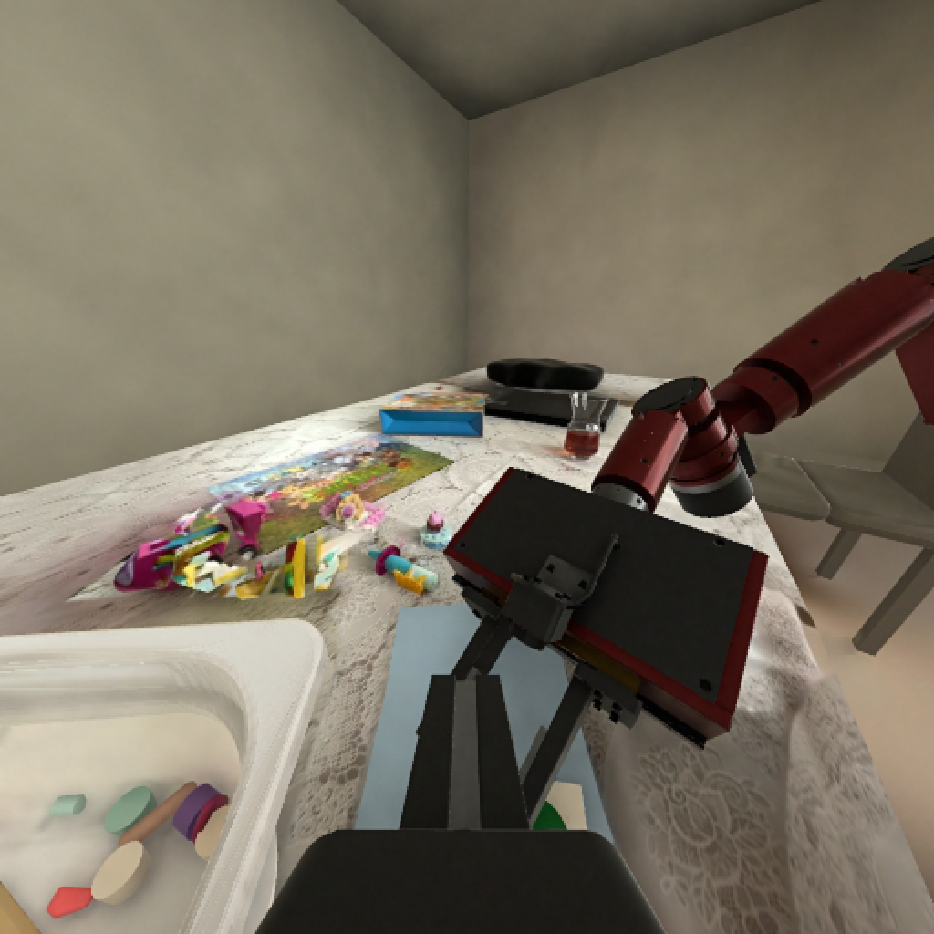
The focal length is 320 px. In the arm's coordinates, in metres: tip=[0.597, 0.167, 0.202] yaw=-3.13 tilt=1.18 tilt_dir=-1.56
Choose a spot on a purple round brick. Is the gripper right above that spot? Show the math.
Purple round brick: at (188, 825)
Spot straight below the gripper: (465, 872)
Offset right in the image ≈ -0.126 m
Offset up in the image ≈ 0.013 m
Image right, in the arm's axes = (cos(yaw), sin(yaw)) = (cos(-3.13), sin(-3.13)) = (-1.000, -0.012)
Image up, in the arm's axes = (-sin(yaw), cos(yaw)) = (0.012, -1.000)
Move = offset right × image right + offset up × image up = -0.126 × (-1.000, -0.012) + 0.013 × (0.012, -1.000) = (0.126, -0.011) m
Goal = tip + move = (0.597, 0.167) + (0.126, -0.011) = (0.723, 0.156) m
Length of the move = √(0.126² + (-0.011)²) = 0.126 m
Lined up (within 0.02 m)? 0.126 ≥ 0.02, so no
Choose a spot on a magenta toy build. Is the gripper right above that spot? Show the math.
Magenta toy build: at (203, 533)
Spot straight below the gripper: (465, 872)
Offset right in the image ≈ -0.258 m
Offset up in the image ≈ 0.206 m
Image right, in the arm's axes = (cos(yaw), sin(yaw)) = (cos(-3.13), sin(-3.13)) = (-1.000, -0.012)
Image up, in the arm's axes = (-sin(yaw), cos(yaw)) = (0.012, -1.000)
Move = offset right × image right + offset up × image up = -0.258 × (-1.000, -0.012) + 0.206 × (0.012, -1.000) = (0.260, -0.203) m
Goal = tip + move = (0.597, 0.167) + (0.260, -0.203) = (0.857, -0.036) m
Length of the move = √(0.260² + (-0.203)²) = 0.330 m
Lined up (within 0.02 m)? 0.330 ≥ 0.02, so no
